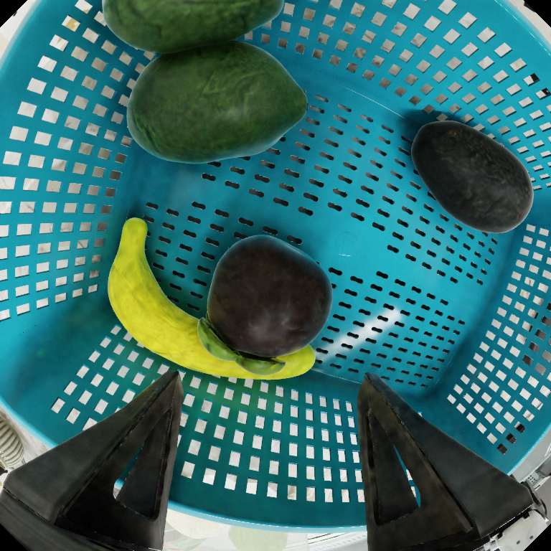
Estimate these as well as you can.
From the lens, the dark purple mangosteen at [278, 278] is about 0.100 meters away.
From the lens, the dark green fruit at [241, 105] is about 0.080 meters away.
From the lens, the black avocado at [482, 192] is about 0.102 meters away.
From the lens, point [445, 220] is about 0.152 meters away.
